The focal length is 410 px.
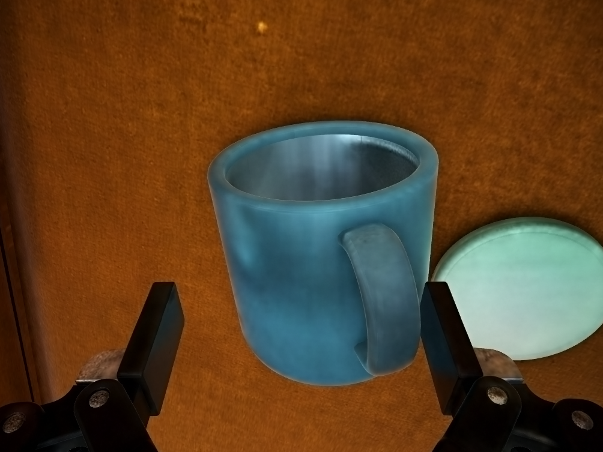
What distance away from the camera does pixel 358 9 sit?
16.0cm

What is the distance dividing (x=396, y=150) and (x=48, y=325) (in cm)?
30.5

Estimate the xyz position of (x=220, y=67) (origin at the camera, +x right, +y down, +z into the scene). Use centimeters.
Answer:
(-3.6, -7.1, 18.2)

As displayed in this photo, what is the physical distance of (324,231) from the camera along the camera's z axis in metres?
0.117

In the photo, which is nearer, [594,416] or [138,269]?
[594,416]

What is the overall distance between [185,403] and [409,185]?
28.0cm

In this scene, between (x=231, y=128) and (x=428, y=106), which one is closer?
(x=428, y=106)

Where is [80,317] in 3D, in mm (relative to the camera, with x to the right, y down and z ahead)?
(-164, 68, 302)

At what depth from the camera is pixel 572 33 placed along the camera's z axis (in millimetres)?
154

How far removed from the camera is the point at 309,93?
0.180m

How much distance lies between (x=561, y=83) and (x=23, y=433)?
210 mm

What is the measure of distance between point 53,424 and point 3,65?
20.3 cm

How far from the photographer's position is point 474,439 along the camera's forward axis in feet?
0.306

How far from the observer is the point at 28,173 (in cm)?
24.9

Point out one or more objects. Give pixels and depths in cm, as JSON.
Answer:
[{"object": "blue mug", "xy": [339, 203], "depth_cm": 11.5}]

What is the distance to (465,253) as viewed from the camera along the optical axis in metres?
0.196

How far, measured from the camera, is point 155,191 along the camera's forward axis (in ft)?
0.740

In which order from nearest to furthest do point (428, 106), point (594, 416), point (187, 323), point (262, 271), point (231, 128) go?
point (594, 416) → point (262, 271) → point (428, 106) → point (231, 128) → point (187, 323)
